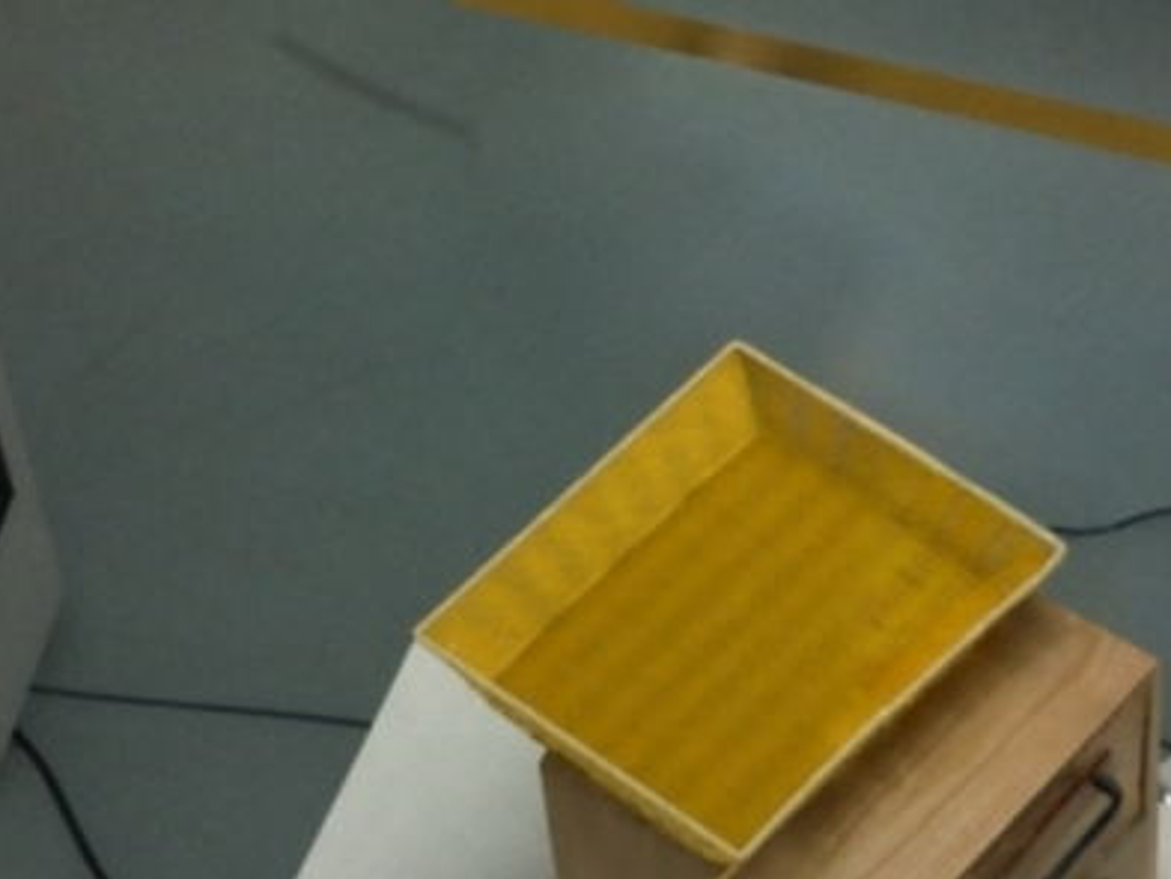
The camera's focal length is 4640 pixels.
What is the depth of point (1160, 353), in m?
5.01
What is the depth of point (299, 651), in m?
4.86
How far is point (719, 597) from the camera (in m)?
3.47
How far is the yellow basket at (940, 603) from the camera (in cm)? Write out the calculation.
Physical size ≈ 35.6 cm
Edges: (566, 760), (902, 440)
Size in pixels = √((902 - 566)² + (760 - 440)²) = 464 px
Distance = focal length × physical size / size in pixels = 4640 × 35.6 / 464 = 356.0 cm
